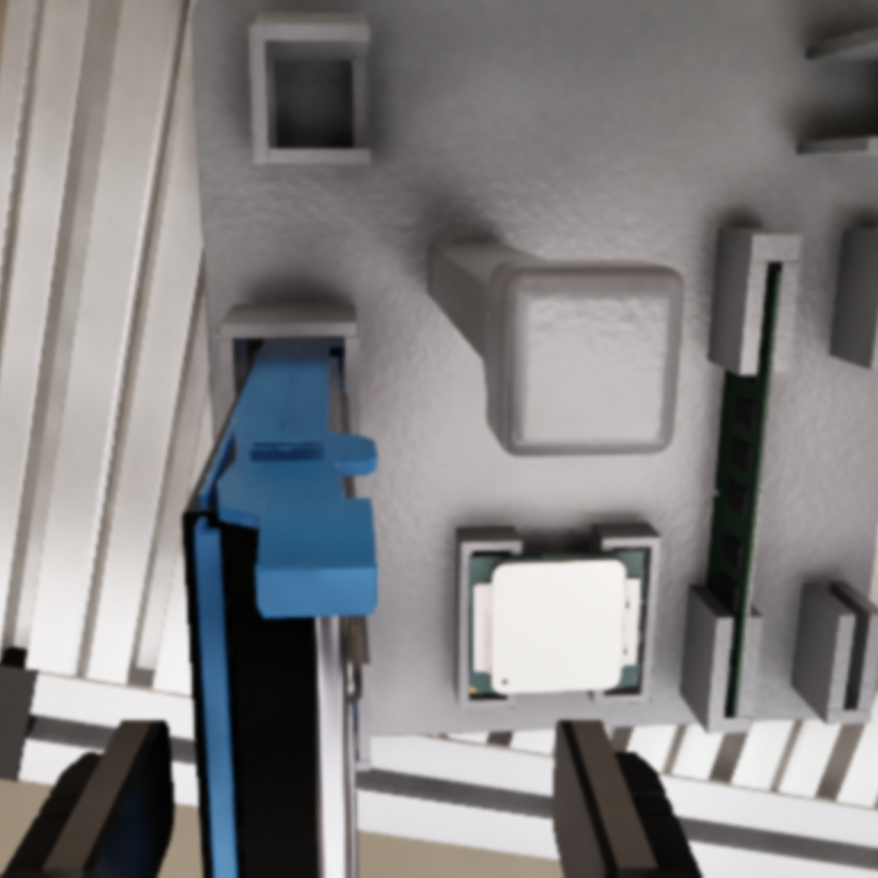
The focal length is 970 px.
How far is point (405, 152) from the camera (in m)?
0.27
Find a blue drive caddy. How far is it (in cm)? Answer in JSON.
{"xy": [286, 778], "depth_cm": 14.5}
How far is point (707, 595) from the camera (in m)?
0.30
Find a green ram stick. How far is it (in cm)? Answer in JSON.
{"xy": [728, 529], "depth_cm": 29.2}
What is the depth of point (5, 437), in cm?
28.7
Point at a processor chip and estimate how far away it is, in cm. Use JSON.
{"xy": [593, 641], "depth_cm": 29.2}
